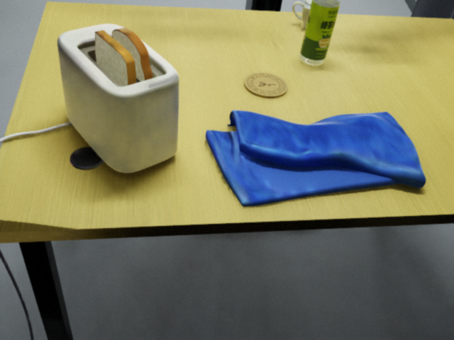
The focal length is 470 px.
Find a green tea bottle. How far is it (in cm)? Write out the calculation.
Position in the image: (315, 27)
Edge pixels: (305, 27), (331, 34)
Apparent span = √((331 − 305)² + (34 − 27)²) = 27 px
Actual span ≈ 6.3 cm
Depth = focal length × actual span ÷ apparent span = 470 × 6.3 ÷ 27 = 109.7 cm
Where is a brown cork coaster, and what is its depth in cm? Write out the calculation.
Position in the image: (269, 84)
Edge pixels: (244, 82), (287, 88)
Apparent span = √((287 − 244)² + (88 − 82)²) = 43 px
Actual span ≈ 9.8 cm
Depth = focal length × actual span ÷ apparent span = 470 × 9.8 ÷ 43 = 107.1 cm
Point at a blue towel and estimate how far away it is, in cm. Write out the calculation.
Position in the image: (291, 168)
Edge pixels: (215, 161), (410, 140)
Apparent span = √((410 − 215)² + (161 − 140)²) = 196 px
Actual span ≈ 37.5 cm
Depth = focal length × actual span ÷ apparent span = 470 × 37.5 ÷ 196 = 89.9 cm
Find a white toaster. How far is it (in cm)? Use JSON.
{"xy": [91, 104], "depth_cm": 74.0}
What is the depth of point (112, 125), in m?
0.722
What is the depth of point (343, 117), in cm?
92.6
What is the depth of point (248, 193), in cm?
77.8
